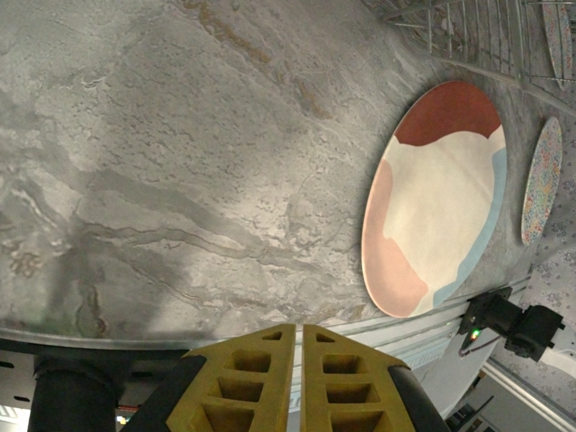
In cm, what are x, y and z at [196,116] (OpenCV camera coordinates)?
(-4.9, -5.3, 14.4)

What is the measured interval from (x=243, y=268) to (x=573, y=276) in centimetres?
81.5

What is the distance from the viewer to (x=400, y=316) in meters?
0.275

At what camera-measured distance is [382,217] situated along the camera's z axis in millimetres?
221

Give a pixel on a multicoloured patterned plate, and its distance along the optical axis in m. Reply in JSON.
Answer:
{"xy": [532, 219], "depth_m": 0.418}

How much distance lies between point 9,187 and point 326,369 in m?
0.176

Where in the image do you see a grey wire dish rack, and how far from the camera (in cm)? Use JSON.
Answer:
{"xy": [517, 16], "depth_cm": 7.2}

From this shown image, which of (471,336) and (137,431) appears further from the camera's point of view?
(471,336)

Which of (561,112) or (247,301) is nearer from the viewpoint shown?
(247,301)

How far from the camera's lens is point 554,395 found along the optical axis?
43.1 centimetres

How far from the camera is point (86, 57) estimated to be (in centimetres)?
10.7

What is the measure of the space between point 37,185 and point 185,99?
0.314 ft

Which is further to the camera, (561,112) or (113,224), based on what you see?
(561,112)

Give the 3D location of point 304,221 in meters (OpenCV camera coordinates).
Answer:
(0.011, 0.004, 0.195)

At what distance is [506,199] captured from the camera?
337 mm

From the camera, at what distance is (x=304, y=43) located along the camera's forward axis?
6.07 inches

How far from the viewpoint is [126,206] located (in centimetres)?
14.2

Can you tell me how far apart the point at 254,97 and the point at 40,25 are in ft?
0.432

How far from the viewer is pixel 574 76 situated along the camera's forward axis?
443 millimetres
